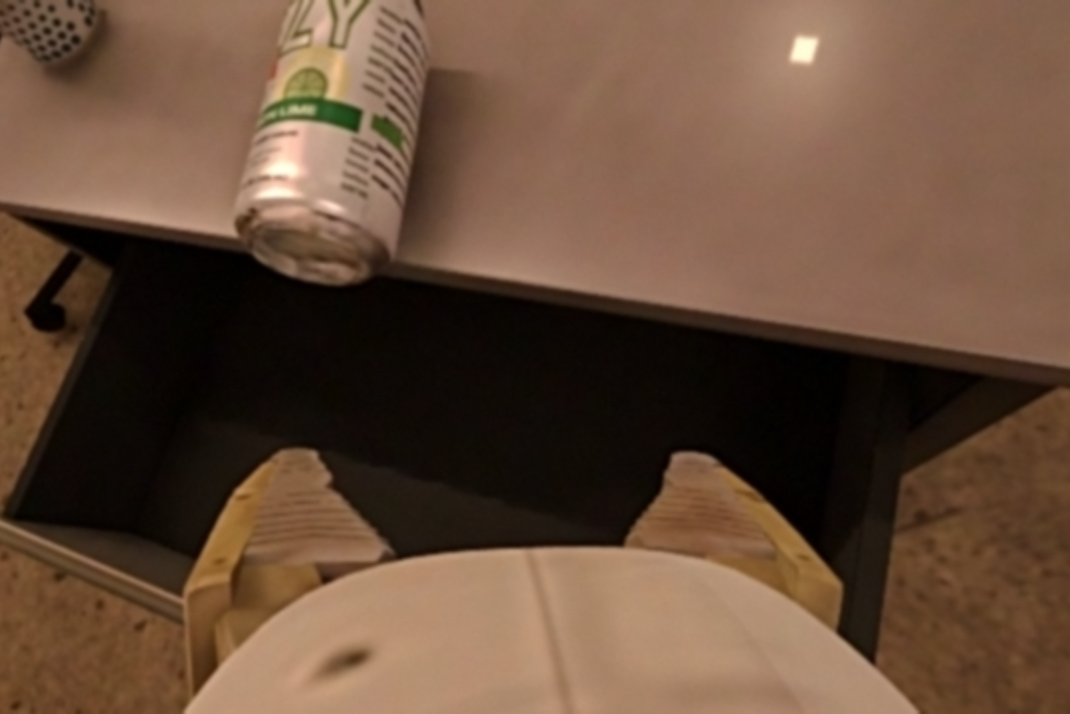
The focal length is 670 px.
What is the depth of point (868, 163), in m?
0.243
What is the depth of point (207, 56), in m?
0.374
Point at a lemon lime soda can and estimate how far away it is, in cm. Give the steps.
Pixel: (329, 84)
Edges: (258, 121), (413, 150)
Span in the image = √((413 - 258)² + (150 - 121)²) = 158 px
Real span ≈ 6.2 cm
Depth = focal length · real span / span in the image = 670 · 6.2 / 158 = 26.3 cm
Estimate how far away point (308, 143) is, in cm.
24.5
